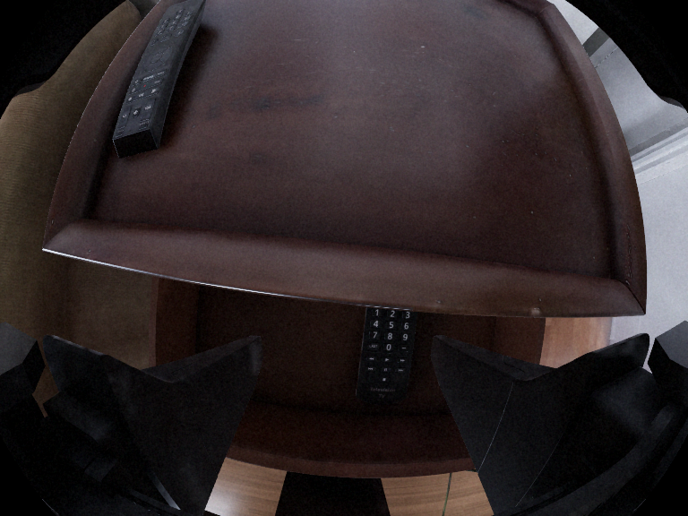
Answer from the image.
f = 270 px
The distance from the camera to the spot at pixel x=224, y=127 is 153 mm.
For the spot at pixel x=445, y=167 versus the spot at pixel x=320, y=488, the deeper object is the spot at pixel x=320, y=488.
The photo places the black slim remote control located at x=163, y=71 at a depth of 137 mm.
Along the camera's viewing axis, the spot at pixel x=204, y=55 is 162 mm out.
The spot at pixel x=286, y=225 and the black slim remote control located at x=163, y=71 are 167 mm apart.
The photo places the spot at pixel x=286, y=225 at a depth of 147 mm.
